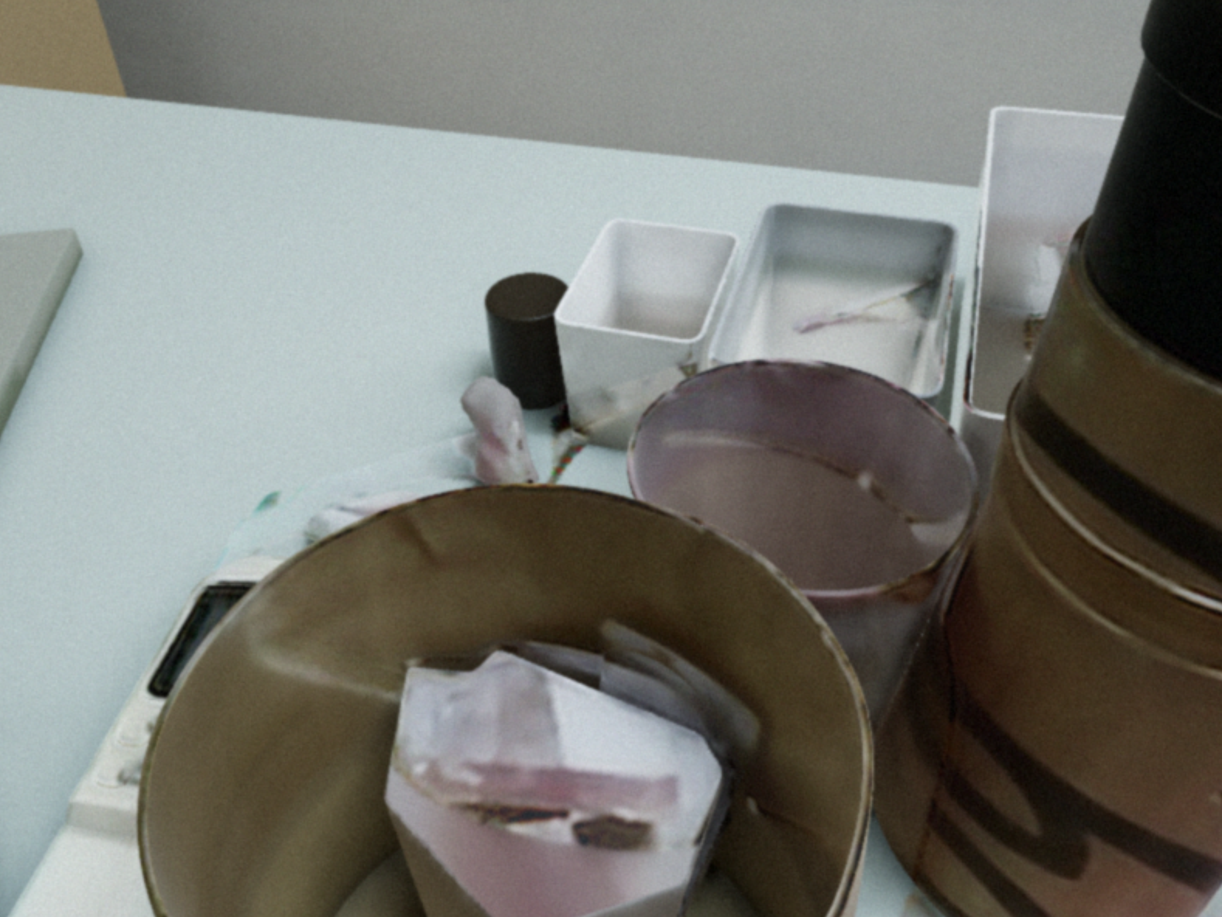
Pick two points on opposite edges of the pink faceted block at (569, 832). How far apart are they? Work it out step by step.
Physical size ≈ 7.0 cm
Edge pixels: (418, 889), (744, 768)
Size in pixels = √((744 − 418)² + (889 − 768)²) = 348 px
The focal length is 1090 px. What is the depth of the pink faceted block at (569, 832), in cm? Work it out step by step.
Distance from the camera = focal length × physical size / size in pixels = 1090 × 7.0 / 348 = 21.9 cm
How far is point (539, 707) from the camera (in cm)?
22.7
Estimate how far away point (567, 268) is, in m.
0.46
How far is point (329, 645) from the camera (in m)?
0.21
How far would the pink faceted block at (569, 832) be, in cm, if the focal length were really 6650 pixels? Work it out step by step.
Distance from the camera = focal length × physical size / size in pixels = 6650 × 7.0 / 348 = 133.8 cm
